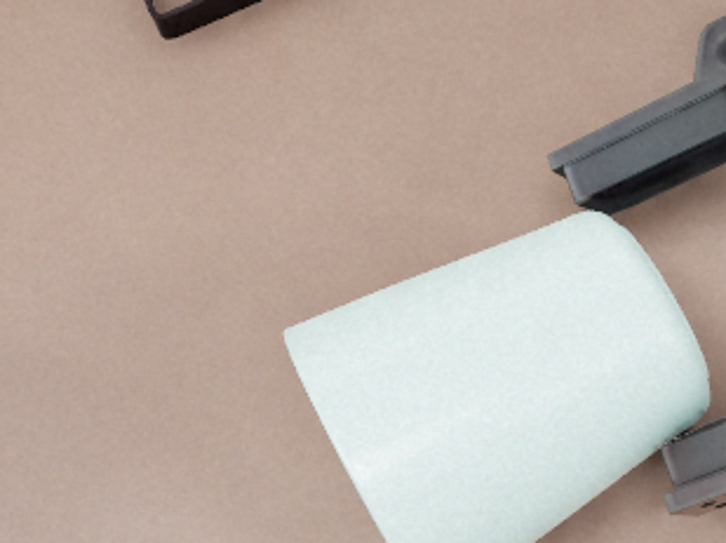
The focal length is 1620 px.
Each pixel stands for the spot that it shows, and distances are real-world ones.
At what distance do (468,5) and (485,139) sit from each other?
0.146ft

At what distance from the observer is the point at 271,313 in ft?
1.515

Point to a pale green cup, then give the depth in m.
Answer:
(595, 349), 0.366 m

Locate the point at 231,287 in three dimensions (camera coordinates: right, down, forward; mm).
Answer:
(-38, 5, 466)

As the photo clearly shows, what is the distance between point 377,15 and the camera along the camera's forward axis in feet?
1.606

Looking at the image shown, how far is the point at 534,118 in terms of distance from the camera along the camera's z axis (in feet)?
1.550

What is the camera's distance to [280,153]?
1.565 feet

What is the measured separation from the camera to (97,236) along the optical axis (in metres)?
0.475

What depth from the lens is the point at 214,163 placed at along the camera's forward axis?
1.569ft

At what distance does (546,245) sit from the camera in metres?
0.382

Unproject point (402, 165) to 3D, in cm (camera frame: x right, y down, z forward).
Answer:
(1.2, -3.1, 47.2)

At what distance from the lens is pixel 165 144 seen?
1.582ft
